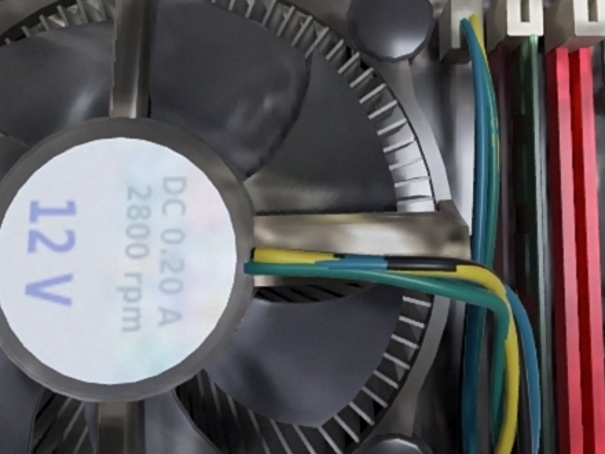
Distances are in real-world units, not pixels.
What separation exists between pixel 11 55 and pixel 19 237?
0.030m

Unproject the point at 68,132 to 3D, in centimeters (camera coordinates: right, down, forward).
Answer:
(-3.0, -1.3, 7.9)

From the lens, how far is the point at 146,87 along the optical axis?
0.263 feet

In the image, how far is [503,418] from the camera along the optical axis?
94mm

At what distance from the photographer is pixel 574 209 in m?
0.118

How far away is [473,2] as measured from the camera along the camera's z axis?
10.8 cm

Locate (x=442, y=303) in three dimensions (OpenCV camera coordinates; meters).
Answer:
(0.022, 0.011, 0.097)

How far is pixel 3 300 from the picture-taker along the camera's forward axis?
0.265 ft

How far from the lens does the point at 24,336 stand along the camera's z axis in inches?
3.19

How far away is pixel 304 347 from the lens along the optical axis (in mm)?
88

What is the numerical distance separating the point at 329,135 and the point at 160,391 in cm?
3.9

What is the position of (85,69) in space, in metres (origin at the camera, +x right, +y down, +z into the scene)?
(-0.033, -0.025, 0.092)

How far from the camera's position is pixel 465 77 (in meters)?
0.124

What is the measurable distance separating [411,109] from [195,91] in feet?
0.113

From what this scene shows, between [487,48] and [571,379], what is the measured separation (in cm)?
6.9

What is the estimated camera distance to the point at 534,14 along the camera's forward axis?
0.105 meters
